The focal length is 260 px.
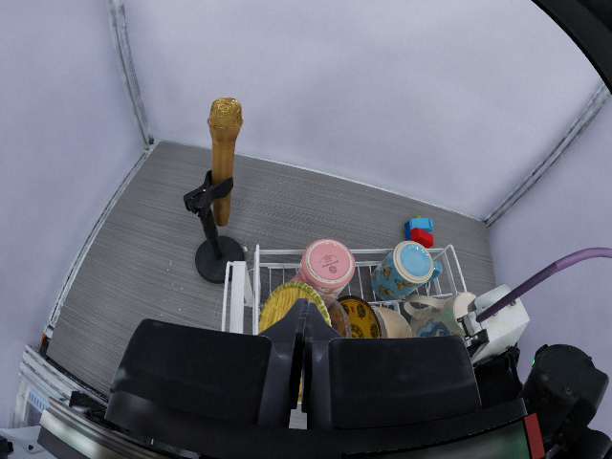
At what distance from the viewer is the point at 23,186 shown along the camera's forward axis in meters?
0.32

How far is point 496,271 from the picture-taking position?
68.8 centimetres

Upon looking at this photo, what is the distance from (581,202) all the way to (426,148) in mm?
451

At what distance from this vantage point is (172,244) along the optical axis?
1.813ft

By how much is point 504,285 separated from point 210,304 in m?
0.50

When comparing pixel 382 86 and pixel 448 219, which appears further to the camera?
pixel 448 219

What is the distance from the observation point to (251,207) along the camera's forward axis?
63.7cm

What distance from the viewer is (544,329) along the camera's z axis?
432mm

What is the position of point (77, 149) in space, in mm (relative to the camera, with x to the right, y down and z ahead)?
(-575, -201, 468)

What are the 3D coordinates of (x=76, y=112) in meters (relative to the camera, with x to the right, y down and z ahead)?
(-0.554, -0.284, 0.422)

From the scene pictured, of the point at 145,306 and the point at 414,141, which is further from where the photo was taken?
the point at 414,141

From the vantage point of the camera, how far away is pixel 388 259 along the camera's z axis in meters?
0.46

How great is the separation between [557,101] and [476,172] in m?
0.32

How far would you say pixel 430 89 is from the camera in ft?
1.60

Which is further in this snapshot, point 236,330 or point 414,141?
point 414,141

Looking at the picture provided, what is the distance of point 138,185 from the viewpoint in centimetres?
62.2

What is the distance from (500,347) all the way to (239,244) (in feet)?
1.72
